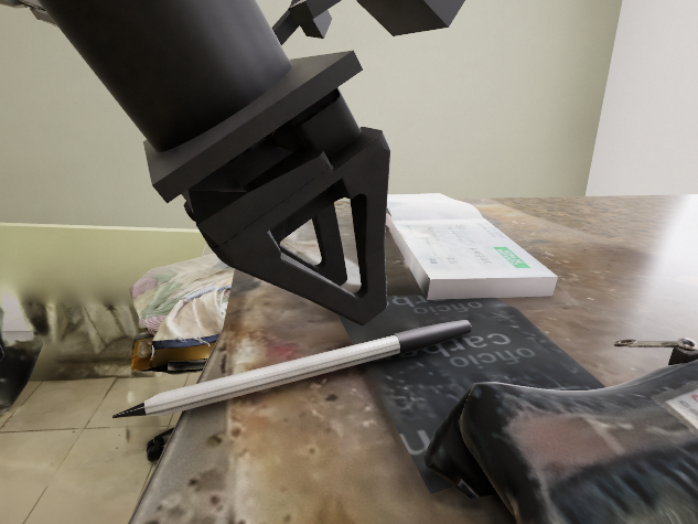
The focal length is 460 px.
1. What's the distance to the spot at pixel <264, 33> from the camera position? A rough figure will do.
6in
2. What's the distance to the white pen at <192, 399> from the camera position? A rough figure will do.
8in
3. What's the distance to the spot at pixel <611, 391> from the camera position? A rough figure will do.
7in
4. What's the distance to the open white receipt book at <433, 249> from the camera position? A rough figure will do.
15in
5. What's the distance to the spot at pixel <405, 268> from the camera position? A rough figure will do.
15in
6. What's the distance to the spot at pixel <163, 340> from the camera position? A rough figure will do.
48in
